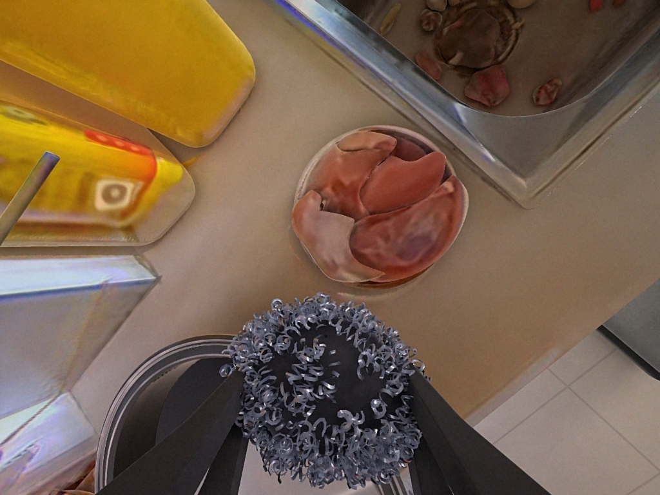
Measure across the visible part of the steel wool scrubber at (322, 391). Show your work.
Physical size ≈ 5.6 cm
Edge pixels: (310, 484), (335, 301)
Size in pixels = √((335 − 310)² + (484 − 301)²) = 185 px
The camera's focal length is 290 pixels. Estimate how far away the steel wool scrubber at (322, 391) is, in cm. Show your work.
Distance from the camera = focal length × physical size / size in pixels = 290 × 5.6 / 185 = 8.8 cm
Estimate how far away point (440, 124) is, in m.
0.27
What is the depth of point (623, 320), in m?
0.68
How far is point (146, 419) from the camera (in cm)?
25.4
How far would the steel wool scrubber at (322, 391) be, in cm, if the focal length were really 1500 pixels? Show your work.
Distance from the camera = focal length × physical size / size in pixels = 1500 × 5.6 / 185 = 45.4 cm
